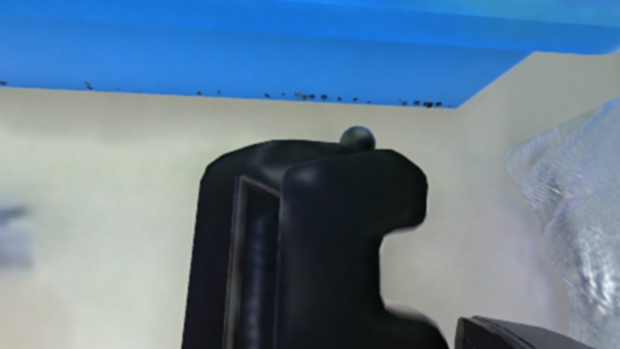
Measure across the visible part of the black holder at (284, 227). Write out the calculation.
Physical size: about 5.5 cm
Opposite edges: (184, 319), (433, 319)
Size in the image = 433 - 184 = 249 px
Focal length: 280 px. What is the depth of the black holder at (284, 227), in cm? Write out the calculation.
Depth = focal length * physical size / size in the image = 280 * 5.5 / 249 = 6.2 cm
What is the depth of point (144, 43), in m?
0.078
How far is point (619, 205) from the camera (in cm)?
8.1
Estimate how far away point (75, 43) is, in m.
0.078
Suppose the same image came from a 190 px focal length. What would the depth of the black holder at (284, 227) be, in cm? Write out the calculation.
Depth = focal length * physical size / size in the image = 190 * 5.5 / 249 = 4.2 cm
